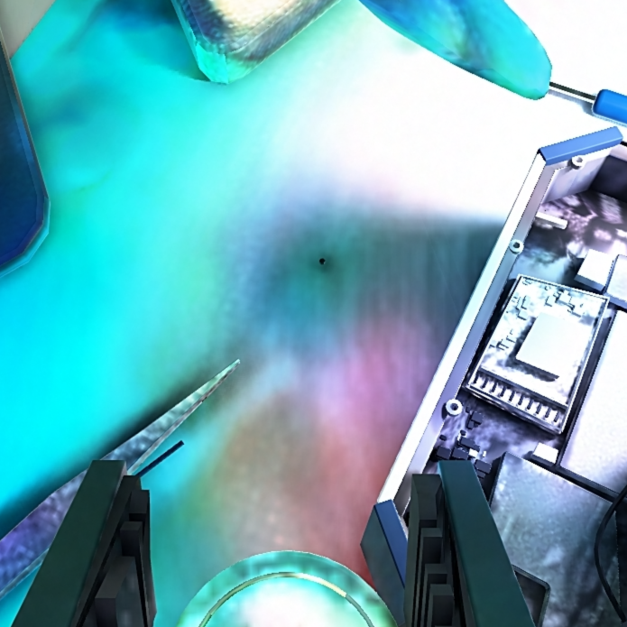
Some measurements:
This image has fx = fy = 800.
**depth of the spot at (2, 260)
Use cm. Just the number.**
22

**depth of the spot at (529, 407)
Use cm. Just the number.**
18

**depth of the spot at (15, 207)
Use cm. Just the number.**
23

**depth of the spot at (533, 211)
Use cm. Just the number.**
19

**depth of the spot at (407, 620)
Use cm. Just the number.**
10

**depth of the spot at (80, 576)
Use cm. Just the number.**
8

